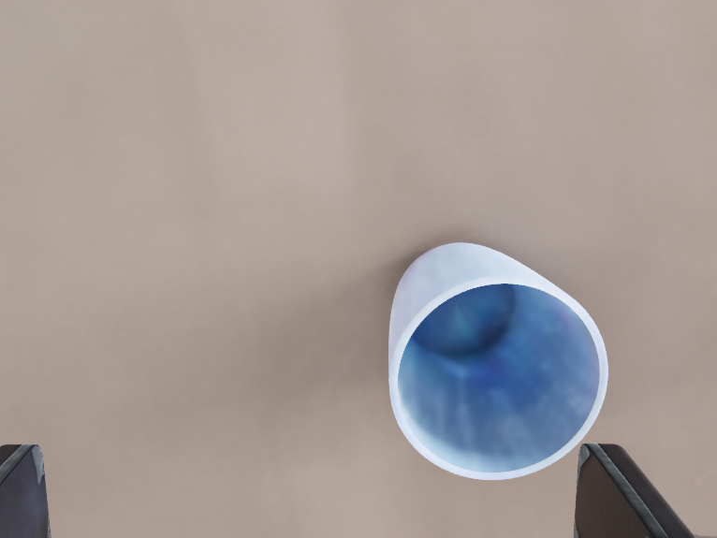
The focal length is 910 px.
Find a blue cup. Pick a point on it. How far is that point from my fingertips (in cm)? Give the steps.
Where the fingertips would meet: pixel (313, 470), depth ≈ 16.1 cm
Blue cup: pixel (503, 377), depth ≈ 40.2 cm
Ahead = object depth − fingertip depth = 40.2 − 16.1 = 24.1 cm
Right of the fingertips ≈ 8.0 cm
Down from the fingertips ≈ 0.1 cm
Straight-line distance = √(ahead² + right² + down²) = √(24.1² + 8.0² + 0.1²) = 25.4 cm
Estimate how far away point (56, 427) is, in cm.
44.6
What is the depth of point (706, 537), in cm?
11.8
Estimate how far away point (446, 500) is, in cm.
46.1
